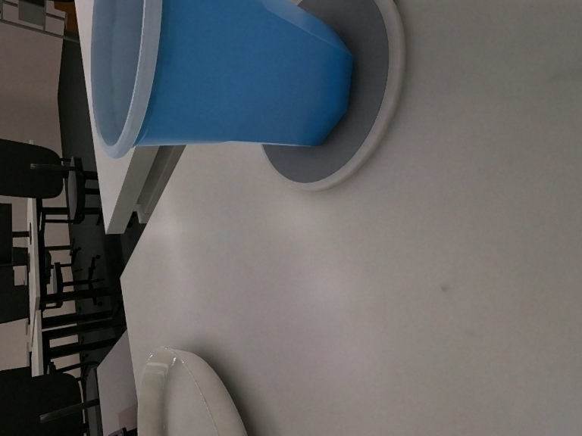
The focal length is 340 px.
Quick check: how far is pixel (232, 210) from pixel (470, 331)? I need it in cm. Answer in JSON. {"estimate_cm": 14.6}
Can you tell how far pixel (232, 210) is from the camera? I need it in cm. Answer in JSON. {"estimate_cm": 21.0}
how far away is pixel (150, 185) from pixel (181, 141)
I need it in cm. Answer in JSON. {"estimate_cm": 40.2}
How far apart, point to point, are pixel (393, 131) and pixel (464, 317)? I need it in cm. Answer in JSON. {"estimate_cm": 6.5}
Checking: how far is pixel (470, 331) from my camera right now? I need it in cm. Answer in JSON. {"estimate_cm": 10.0}
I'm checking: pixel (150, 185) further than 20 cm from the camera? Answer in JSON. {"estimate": true}
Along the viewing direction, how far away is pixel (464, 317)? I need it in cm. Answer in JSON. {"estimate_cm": 10.2}
